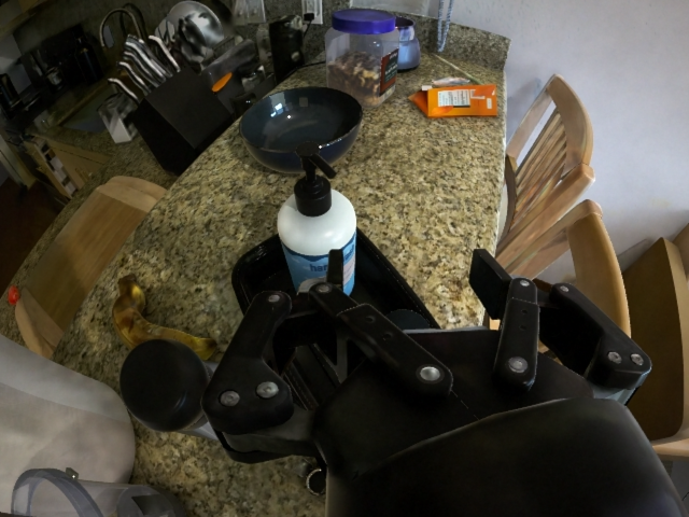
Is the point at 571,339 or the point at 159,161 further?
the point at 159,161

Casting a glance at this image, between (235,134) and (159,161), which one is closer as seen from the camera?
(235,134)

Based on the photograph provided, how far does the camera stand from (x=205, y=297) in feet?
1.131

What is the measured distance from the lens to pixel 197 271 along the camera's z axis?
36.4 centimetres

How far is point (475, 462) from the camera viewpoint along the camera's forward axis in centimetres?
3.4

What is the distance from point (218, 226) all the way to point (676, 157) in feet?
4.149

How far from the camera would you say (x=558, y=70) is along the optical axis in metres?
0.623

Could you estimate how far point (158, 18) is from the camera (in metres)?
0.907

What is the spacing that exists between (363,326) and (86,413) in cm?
28.7

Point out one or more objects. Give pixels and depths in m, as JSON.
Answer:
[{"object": "dark blue bowl", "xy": [266, 126], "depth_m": 0.483}, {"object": "clear jar", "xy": [352, 70], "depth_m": 0.492}, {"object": "black knife block", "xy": [172, 134], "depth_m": 0.510}]

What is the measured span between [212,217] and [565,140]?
68.6 centimetres

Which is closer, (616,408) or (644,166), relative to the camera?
(616,408)

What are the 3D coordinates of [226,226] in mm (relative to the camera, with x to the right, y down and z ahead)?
(-157, -42, 401)

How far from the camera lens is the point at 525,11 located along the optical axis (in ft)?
1.772

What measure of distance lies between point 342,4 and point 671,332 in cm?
143.0

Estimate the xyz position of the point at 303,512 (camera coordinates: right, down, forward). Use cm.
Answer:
(-3.8, 23.4, 22.5)

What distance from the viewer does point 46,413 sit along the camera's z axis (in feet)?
0.475

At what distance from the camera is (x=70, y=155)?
963mm
